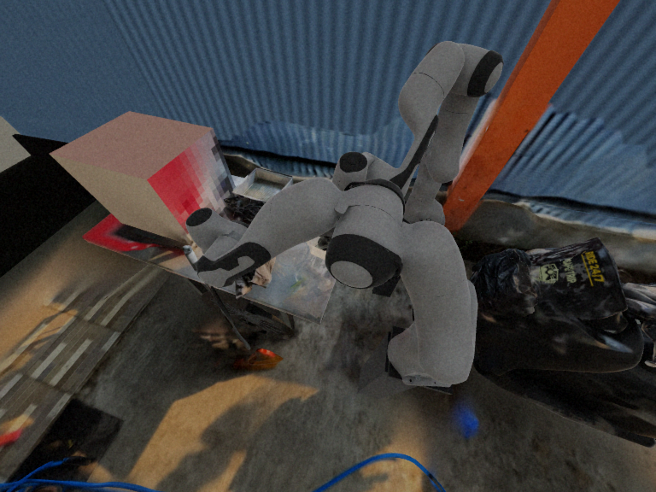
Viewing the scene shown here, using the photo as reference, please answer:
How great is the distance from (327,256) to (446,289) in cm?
20.7

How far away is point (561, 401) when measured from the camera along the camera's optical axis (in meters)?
1.215

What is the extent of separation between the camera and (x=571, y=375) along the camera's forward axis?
1128 millimetres

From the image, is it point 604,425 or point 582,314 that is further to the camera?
point 604,425

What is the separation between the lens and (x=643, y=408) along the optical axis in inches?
39.42

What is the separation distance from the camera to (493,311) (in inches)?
37.35

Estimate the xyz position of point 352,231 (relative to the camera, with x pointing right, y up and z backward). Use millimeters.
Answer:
(36, 21, -346)

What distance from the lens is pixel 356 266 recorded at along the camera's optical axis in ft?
1.081

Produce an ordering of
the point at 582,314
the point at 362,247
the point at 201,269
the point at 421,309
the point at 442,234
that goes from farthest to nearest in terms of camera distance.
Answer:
the point at 582,314 > the point at 201,269 > the point at 421,309 > the point at 442,234 > the point at 362,247

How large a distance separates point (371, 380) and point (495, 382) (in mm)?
766

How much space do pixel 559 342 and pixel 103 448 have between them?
227.2cm

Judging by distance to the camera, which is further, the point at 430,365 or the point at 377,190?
the point at 430,365

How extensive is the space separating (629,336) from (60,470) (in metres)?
2.630

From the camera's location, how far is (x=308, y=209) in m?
0.371

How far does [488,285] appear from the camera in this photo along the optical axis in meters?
1.004

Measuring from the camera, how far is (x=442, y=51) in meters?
0.566

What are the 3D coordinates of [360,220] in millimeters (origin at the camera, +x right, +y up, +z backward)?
(50, 38, -354)

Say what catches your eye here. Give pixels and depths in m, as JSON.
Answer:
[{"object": "black plastic bag", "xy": [500, 280], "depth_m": 0.946}, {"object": "black doormat", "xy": [99, 431], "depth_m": 1.336}]
